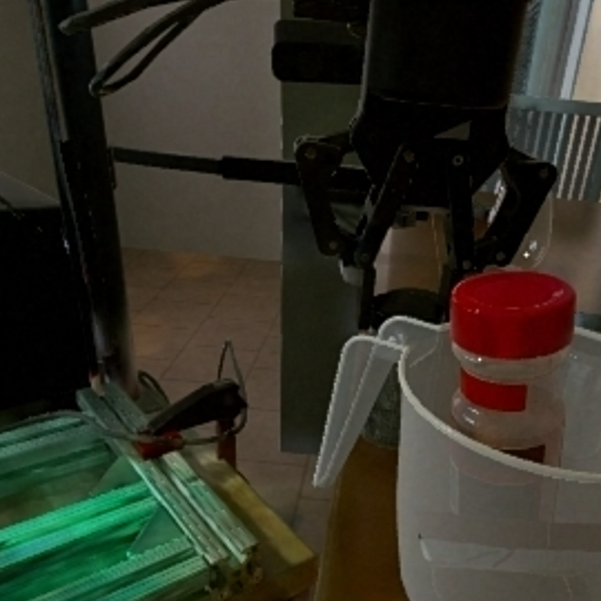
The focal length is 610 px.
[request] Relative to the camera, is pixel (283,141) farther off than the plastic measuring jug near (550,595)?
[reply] yes
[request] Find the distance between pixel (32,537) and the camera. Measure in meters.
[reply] ~0.422 m
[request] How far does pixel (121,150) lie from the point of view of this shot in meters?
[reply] ~0.802 m
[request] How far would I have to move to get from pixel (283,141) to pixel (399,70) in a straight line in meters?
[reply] ~1.311 m
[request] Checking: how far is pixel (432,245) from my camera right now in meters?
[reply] ~0.869 m
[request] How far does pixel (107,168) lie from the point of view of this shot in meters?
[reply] ~0.565 m
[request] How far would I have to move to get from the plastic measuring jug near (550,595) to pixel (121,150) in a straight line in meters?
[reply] ~0.723 m
